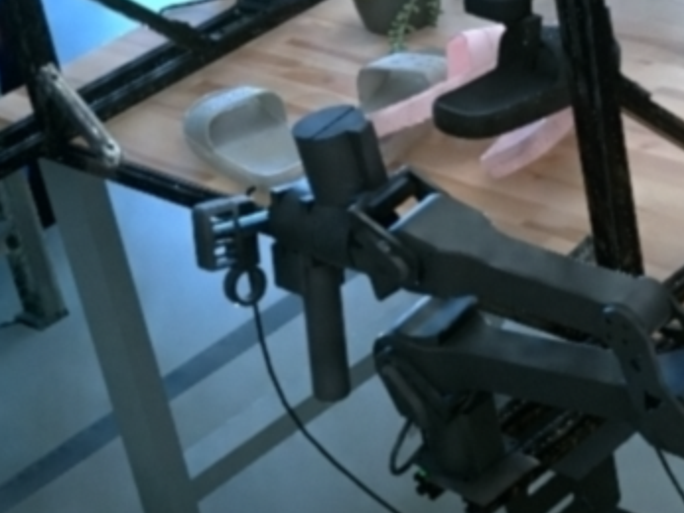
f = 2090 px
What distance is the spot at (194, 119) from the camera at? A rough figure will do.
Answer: Around 234 centimeters.
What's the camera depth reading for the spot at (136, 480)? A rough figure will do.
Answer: Estimated at 289 centimeters.
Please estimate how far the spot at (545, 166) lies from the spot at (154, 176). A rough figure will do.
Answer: 45 centimeters
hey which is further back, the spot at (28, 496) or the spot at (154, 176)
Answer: The more distant is the spot at (28, 496).
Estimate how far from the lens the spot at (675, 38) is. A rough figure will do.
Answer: 238 centimeters from the camera.
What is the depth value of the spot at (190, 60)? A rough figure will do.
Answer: It's about 255 centimeters away.
